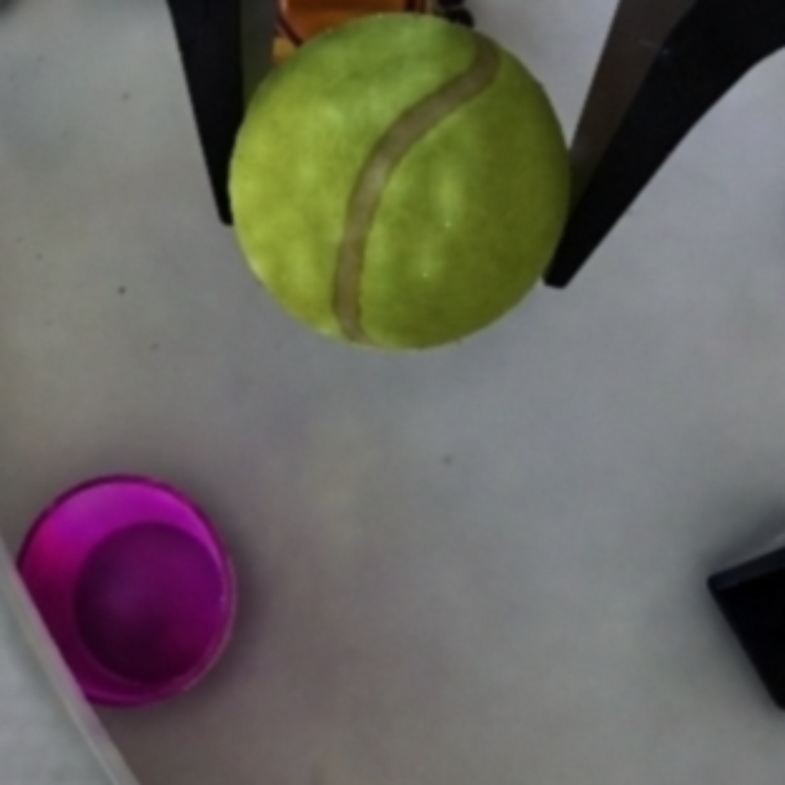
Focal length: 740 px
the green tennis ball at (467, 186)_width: 57 mm
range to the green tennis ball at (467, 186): 105 mm
